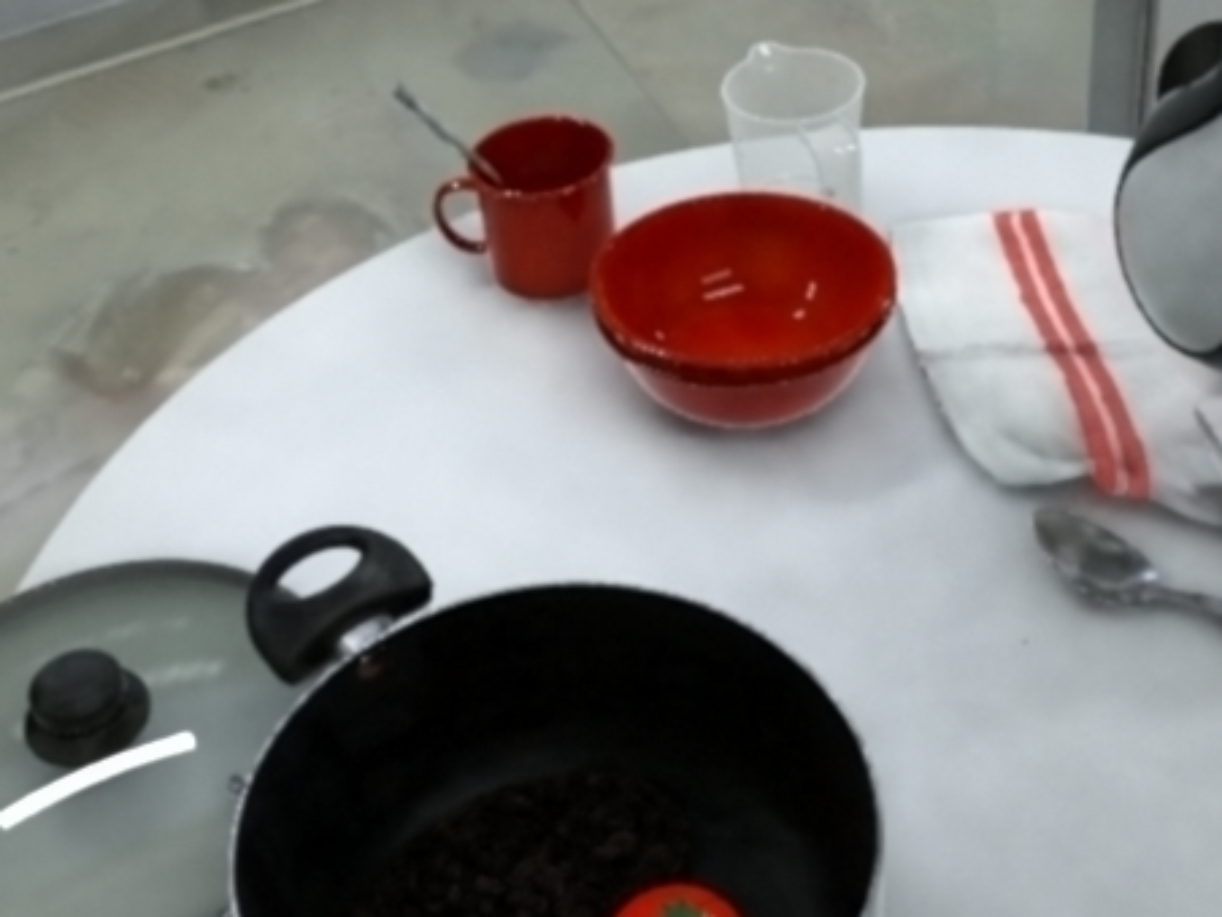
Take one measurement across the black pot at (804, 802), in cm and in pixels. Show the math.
True size ≈ 25.9 cm
Edge pixels: (227, 884), (884, 884)
Size in pixels = 884 - 227 = 657 px
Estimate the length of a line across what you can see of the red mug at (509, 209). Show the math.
True size ≈ 11.1 cm
Edge pixels: (432, 209), (615, 209)
Size in pixels = 615 - 432 = 183 px
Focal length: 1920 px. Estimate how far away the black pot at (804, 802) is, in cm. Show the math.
Depth = focal length · true size / size in pixels = 1920 · 25.9 / 657 = 75.7 cm
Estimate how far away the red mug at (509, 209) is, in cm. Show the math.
Depth = focal length · true size / size in pixels = 1920 · 11.1 / 183 = 116.5 cm
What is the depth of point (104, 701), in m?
0.87
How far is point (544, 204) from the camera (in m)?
1.10
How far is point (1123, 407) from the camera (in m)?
0.98
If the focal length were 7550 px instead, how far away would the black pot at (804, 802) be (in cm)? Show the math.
Depth = focal length · true size / size in pixels = 7550 · 25.9 / 657 = 297.6 cm
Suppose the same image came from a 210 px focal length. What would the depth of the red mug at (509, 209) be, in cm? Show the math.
Depth = focal length · true size / size in pixels = 210 · 11.1 / 183 = 12.7 cm
